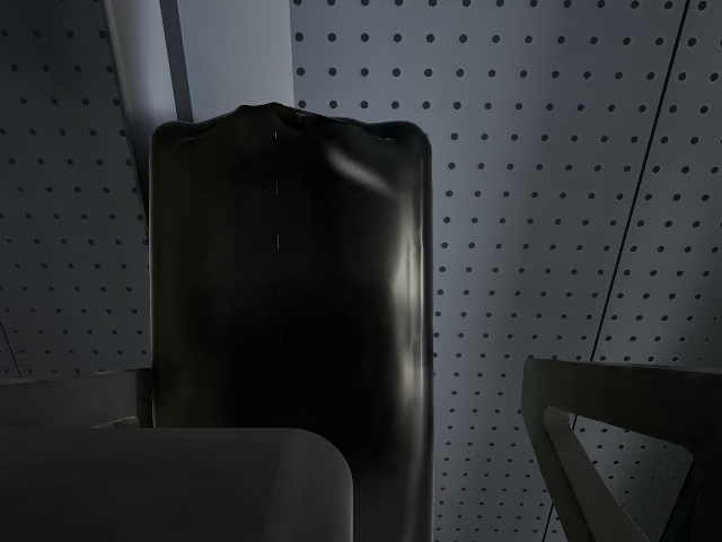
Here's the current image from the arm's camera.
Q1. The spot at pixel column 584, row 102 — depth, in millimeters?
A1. The depth is 411 millimeters.

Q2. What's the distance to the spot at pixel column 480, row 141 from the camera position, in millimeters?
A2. I'd say 427 millimeters.

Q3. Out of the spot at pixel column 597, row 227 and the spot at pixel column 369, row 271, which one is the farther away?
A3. The spot at pixel column 597, row 227 is further away.

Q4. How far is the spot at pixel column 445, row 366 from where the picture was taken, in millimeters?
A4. Its depth is about 535 millimeters.

